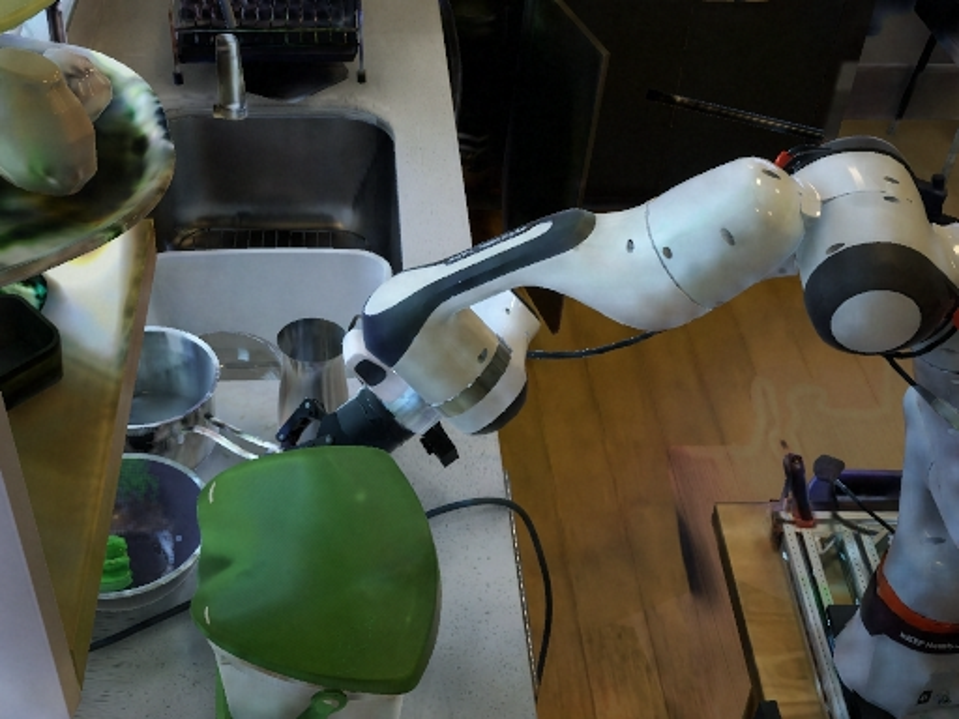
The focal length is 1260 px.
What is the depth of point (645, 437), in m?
2.868
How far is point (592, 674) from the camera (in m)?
2.373
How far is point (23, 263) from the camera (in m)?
0.693
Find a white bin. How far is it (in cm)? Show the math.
Position in the image: (300, 628)
Endpoints: (197, 582), (441, 582)
Apparent size = 441 - 197 = 244 px
Actual size ≈ 20.8 cm
Distance from the camera = focal length × actual size / apparent size = 1260 × 20.8 / 244 = 107.4 cm
